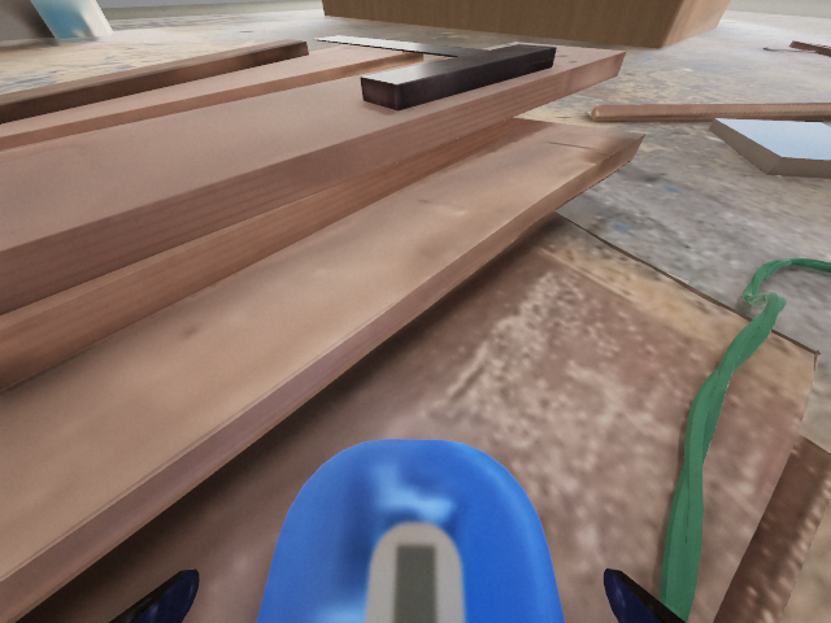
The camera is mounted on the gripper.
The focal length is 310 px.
distance, fingertips to the dark grey try square at (505, 62): 259 mm
L/R of the long brown board at (199, 357) w.r.t. gripper: Left
the brown wooden board at (100, 316) lateral offset from the fingertips: 107 mm to the left
jaw alignment to the brown wooden plank at (217, 173): 74 mm to the left / 110 mm up
